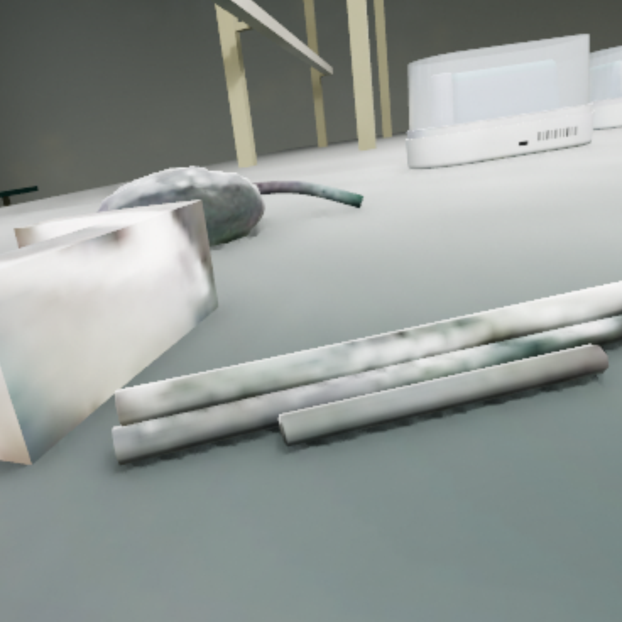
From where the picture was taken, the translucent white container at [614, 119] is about 28.4 inches away.
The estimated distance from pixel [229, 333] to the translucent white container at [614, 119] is 29.8 inches.
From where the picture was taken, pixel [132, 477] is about 2.9 inches away.
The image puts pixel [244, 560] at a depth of 2.3 inches.
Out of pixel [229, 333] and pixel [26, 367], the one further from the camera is pixel [229, 333].
